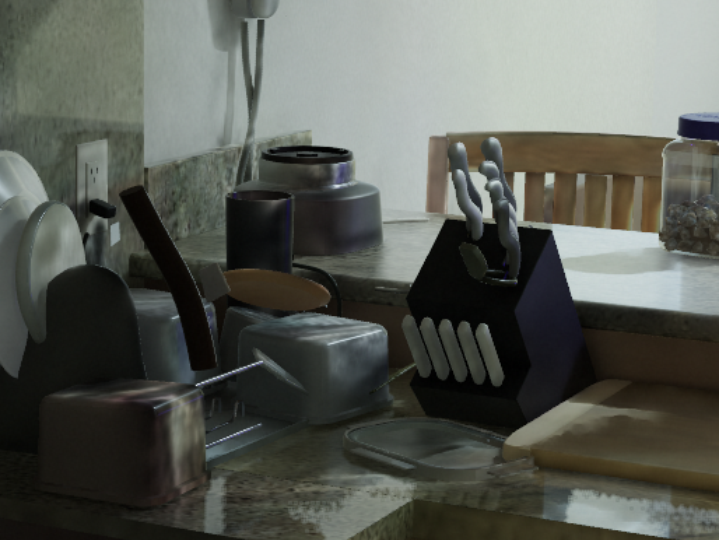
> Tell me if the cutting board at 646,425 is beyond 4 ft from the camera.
Yes.
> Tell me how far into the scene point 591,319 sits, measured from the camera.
About 8.2 ft.
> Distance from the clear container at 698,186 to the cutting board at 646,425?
1.8 ft
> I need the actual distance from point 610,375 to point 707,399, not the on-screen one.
~0.4 ft
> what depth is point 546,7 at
The camera is 13.3 ft from point 546,7.
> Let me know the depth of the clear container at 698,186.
The camera is 9.1 ft from the clear container at 698,186.
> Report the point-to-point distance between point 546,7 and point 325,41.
Straight line: 3.0 ft.
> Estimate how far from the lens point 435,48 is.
Somewhere near 11.8 ft.
